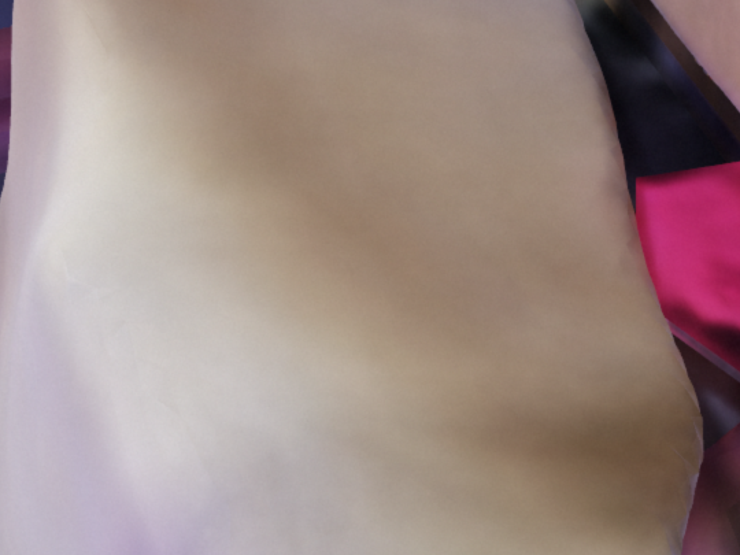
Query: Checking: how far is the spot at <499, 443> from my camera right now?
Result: 80.6 centimetres
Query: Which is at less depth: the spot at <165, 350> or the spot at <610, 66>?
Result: the spot at <165, 350>
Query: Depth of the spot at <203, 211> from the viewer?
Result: 84.1 centimetres
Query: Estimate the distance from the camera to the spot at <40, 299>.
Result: 82.7 centimetres
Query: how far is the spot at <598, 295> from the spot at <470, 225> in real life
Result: 4.0 centimetres
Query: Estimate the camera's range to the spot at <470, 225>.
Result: 88.7 centimetres
